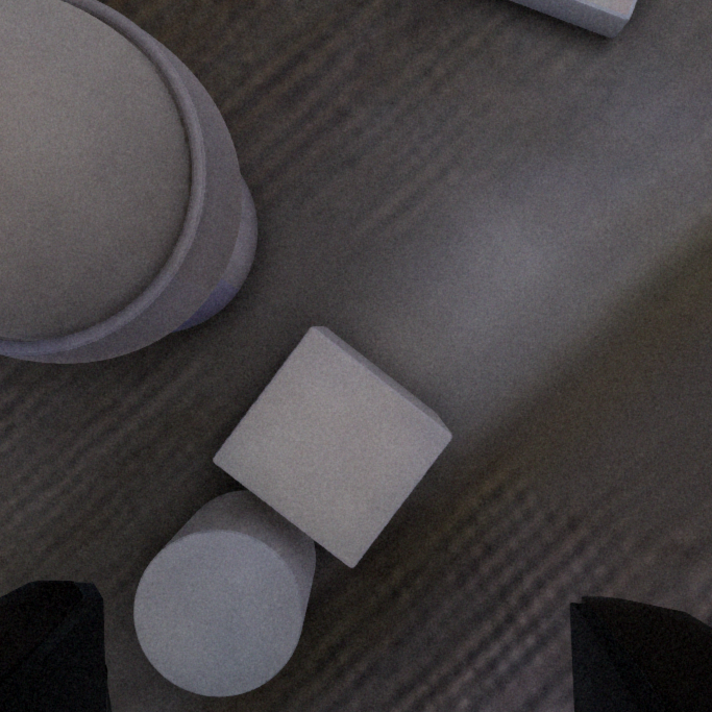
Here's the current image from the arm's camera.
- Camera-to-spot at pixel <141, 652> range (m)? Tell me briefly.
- The depth is 0.152 m.
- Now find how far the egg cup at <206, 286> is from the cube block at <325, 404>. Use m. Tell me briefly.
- It comes to 0.029 m.
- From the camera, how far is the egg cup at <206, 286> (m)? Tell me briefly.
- Close to 0.103 m.
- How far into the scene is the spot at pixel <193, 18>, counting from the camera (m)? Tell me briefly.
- I'd say 0.147 m.
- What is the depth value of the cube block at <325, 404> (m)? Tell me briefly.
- Depth: 0.119 m.
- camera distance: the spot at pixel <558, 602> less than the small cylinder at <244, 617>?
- No.
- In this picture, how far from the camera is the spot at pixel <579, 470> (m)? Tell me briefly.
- Looks like 0.149 m.
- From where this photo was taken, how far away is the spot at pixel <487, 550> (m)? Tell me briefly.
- Estimated at 0.150 m.
